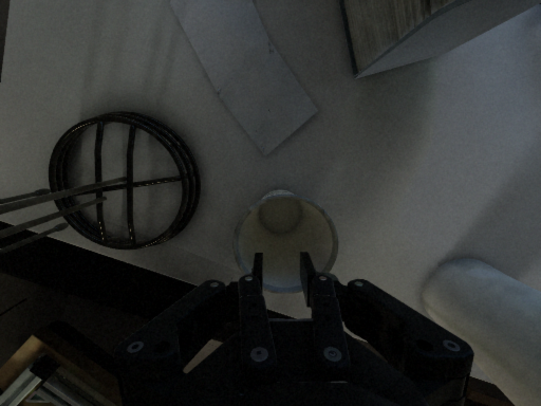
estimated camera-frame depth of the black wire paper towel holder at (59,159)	0.29 m
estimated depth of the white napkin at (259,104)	0.29 m
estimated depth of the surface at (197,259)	0.34 m
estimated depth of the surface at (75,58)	0.29 m
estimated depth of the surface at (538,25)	0.27 m
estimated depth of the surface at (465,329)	0.27 m
